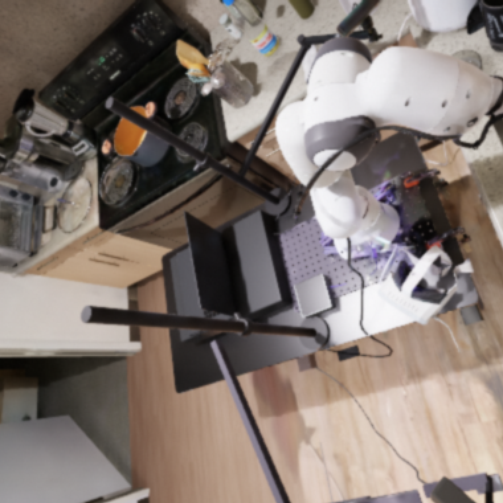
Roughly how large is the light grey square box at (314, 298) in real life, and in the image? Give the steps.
Physical size ≈ 12.4 cm
Edge pixels: (309, 278), (319, 313)
Size in pixels = √((319 - 309)² + (313 - 278)²) = 36 px
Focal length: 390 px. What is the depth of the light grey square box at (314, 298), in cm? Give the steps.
Depth = focal length × physical size / size in pixels = 390 × 12.4 / 36 = 134.3 cm
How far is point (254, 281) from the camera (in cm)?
138.2
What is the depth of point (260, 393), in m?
2.243
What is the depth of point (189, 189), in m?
1.674
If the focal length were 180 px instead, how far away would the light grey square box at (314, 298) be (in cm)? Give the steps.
Depth = focal length × physical size / size in pixels = 180 × 12.4 / 36 = 62.0 cm
